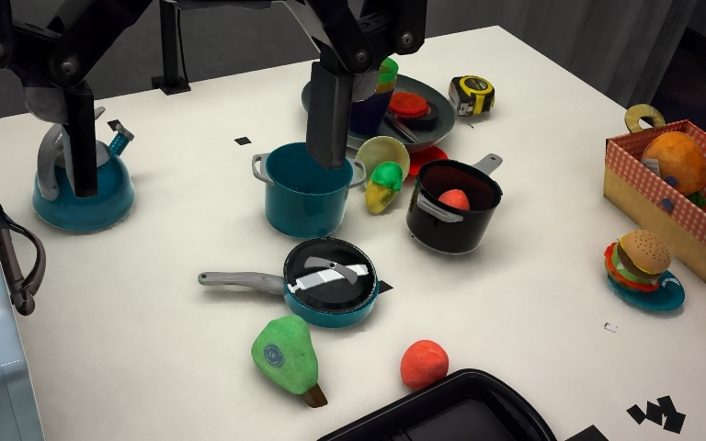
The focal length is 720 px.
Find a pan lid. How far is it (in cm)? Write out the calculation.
Pixel: (314, 270)
Opposite edges: (283, 275), (376, 275)
Apparent size = 376 - 283 = 93 px
Physical size ~ 11.3 cm
Distance from the camera = focal length * physical size / apparent size = 720 * 11.3 / 93 = 87.5 cm
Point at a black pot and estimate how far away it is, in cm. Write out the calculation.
Pixel: (446, 238)
Opposite edges: (413, 189), (496, 210)
Apparent size = sqrt((496 - 413)**2 + (210 - 189)**2) = 86 px
Physical size ~ 10.8 cm
Distance from the camera = focal length * physical size / apparent size = 720 * 10.8 / 86 = 90.4 cm
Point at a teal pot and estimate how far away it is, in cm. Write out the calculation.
Pixel: (293, 175)
Opposite edges: (253, 175), (346, 204)
Apparent size = sqrt((346 - 253)**2 + (204 - 175)**2) = 97 px
Physical size ~ 12.5 cm
Distance from the camera = focal length * physical size / apparent size = 720 * 12.5 / 97 = 92.8 cm
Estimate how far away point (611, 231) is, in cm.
105.6
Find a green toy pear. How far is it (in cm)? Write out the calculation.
Pixel: (272, 356)
Opposite edges: (263, 372), (317, 357)
Apparent size = sqrt((317 - 263)**2 + (372 - 357)**2) = 56 px
Physical size ~ 5.8 cm
Distance from the camera = focal length * physical size / apparent size = 720 * 5.8 / 56 = 74.6 cm
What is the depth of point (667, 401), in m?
0.826
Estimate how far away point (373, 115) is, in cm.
109.7
